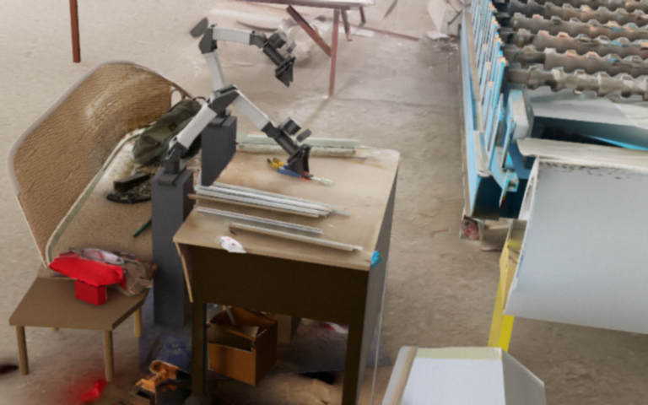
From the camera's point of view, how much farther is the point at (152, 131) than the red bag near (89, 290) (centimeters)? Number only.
125

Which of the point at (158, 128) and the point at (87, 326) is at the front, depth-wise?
point at (87, 326)

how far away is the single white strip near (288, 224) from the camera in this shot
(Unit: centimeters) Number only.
333

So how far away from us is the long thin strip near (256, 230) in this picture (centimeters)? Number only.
326

